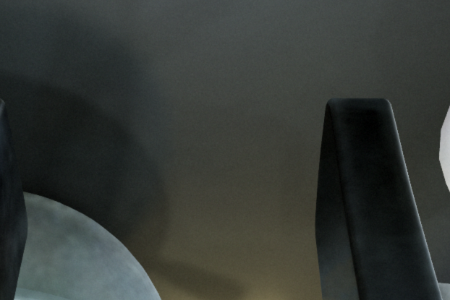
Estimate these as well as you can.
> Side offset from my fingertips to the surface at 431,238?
Right: 0.096 m
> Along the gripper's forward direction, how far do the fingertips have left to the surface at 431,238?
Roughly 0.180 m
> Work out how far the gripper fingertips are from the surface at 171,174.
Roughly 0.225 m
